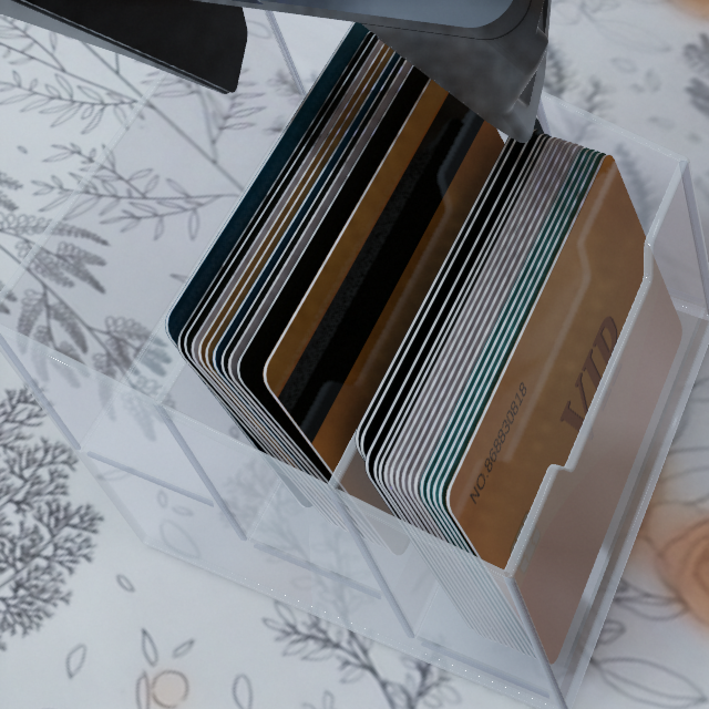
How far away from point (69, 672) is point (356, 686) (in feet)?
0.18

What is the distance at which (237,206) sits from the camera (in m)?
0.26

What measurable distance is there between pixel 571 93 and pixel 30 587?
0.18 metres

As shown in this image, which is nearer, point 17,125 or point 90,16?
point 90,16

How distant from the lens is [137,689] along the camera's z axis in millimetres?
282

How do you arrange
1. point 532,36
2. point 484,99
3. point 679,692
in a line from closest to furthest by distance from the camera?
point 532,36
point 484,99
point 679,692

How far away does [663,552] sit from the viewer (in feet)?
0.98

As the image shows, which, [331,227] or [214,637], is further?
[214,637]

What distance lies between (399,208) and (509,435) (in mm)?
48

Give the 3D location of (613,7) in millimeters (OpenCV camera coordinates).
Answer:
(69, -92, 390)

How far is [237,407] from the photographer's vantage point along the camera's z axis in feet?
0.84

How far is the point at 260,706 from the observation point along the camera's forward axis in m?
0.28

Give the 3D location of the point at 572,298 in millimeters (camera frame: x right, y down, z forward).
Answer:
(41, -11, 276)

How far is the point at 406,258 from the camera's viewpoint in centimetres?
27.5

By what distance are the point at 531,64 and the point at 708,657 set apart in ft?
0.50

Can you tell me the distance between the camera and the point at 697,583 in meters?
0.29

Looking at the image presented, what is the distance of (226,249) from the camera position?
26.0 cm

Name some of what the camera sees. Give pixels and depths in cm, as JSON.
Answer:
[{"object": "blue credit card", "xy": [294, 126], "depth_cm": 27.4}]
